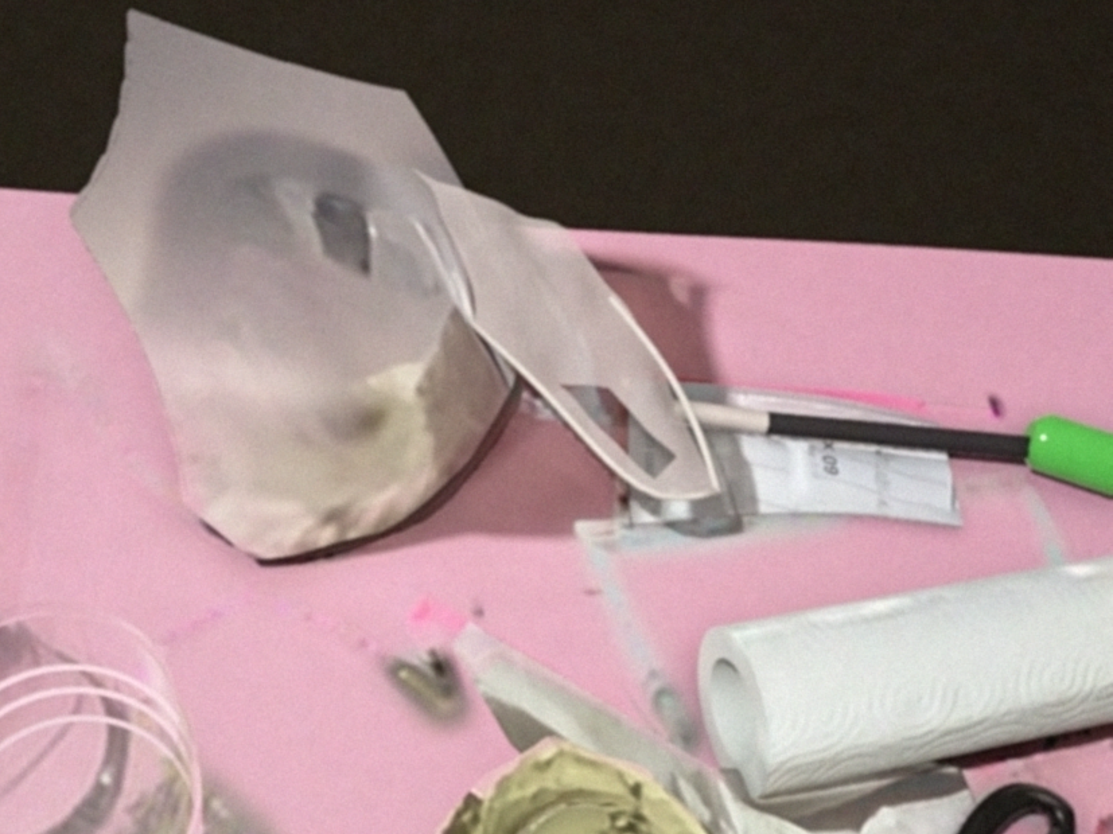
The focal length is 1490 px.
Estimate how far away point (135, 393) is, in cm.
64.2
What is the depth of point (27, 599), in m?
0.587
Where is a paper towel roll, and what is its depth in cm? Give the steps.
Position in the image: (798, 704)
Endpoints: (899, 593), (930, 759)
Apparent size = sqrt((930 - 899)^2 + (759 - 593)^2) = 169 px
Real size ≈ 6.3 cm
Distance from the camera = focal length * real size / apparent size = 1490 * 6.3 / 169 = 55.5 cm
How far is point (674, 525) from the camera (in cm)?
63.9
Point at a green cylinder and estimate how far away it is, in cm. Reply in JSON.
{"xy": [1081, 447], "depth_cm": 65.5}
